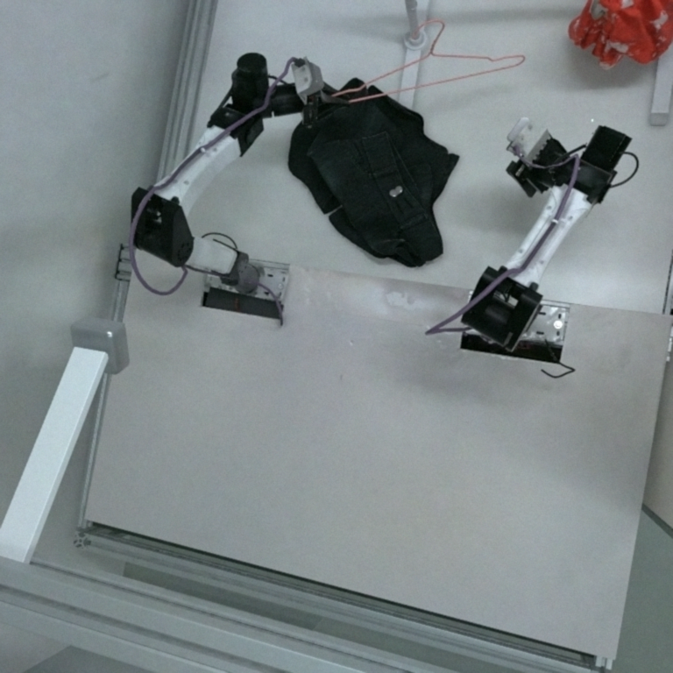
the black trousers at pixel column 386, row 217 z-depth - 5ft
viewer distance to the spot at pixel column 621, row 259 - 5ft
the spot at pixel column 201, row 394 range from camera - 5ft
